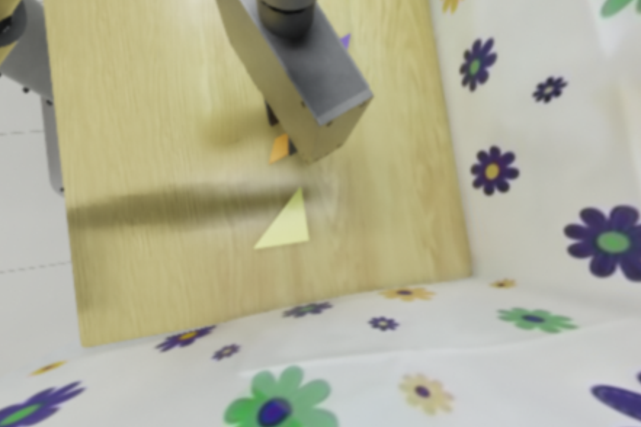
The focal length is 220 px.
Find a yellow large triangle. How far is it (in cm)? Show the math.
Pixel: (292, 217)
Opposite edges: (277, 218), (307, 240)
Size in the image = √((307 − 277)² + (240 − 218)²) = 37 px
Real size ≈ 5.7 cm
Distance from the camera = focal length × real size / size in the image = 220 × 5.7 / 37 = 33.9 cm
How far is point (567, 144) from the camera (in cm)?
22.4
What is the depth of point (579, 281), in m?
0.225
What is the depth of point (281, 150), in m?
0.328
